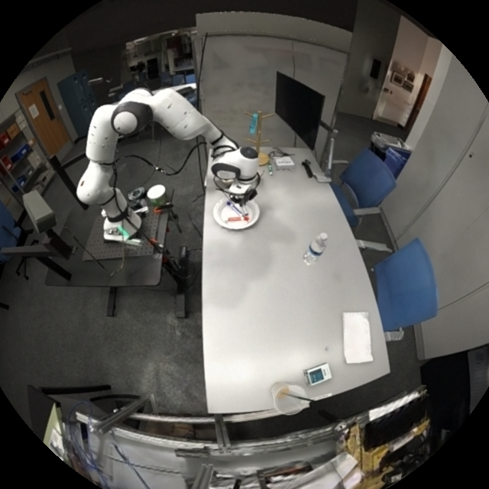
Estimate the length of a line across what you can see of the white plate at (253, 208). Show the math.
True span ≈ 22.2 cm
Edges: (213, 210), (258, 216)
Span in the image = √((258 - 213)² + (216 - 210)²) = 45 px
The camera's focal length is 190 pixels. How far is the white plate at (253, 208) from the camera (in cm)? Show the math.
Distance from the camera = focal length × true span / span in the image = 190 × 22.2 / 45 = 93.7 cm
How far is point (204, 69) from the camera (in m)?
1.123
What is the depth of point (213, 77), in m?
1.203
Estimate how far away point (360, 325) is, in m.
0.666
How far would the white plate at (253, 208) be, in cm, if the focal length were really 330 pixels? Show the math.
Distance from the camera = focal length × true span / span in the image = 330 × 22.2 / 45 = 162.8 cm
